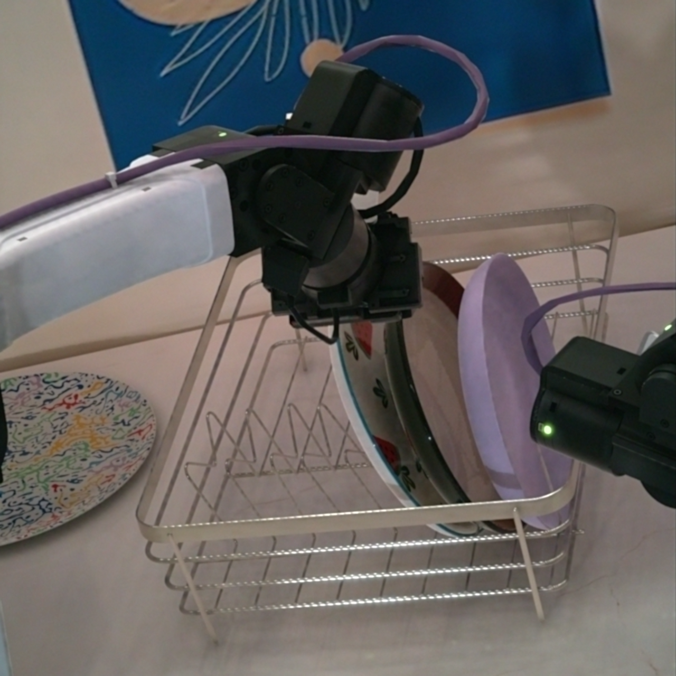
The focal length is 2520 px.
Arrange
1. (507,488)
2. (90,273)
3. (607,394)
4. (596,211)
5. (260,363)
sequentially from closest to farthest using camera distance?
(90,273)
(607,394)
(507,488)
(596,211)
(260,363)

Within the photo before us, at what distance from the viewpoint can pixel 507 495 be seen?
170.9 cm

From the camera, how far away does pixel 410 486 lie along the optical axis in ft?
5.751

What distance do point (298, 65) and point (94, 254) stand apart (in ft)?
2.391

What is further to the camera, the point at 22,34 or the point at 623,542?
the point at 22,34

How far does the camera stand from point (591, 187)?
2.156 meters

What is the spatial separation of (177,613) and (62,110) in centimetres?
48.0

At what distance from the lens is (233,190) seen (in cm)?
143.4

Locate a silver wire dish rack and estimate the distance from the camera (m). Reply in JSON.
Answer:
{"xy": [175, 534], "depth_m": 1.716}

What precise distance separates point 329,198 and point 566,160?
0.696 meters

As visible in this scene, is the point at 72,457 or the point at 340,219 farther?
the point at 72,457

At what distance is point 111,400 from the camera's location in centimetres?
210.0

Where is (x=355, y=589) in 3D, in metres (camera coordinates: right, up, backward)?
(0.013, -0.181, -1.808)

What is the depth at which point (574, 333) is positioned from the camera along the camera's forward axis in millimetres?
2049

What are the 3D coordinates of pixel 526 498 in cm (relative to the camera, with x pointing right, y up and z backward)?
(12.7, -10.9, -170.2)

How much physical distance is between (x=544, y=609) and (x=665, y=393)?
14.52 inches

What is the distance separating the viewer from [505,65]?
2094 mm

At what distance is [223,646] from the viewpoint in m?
1.783
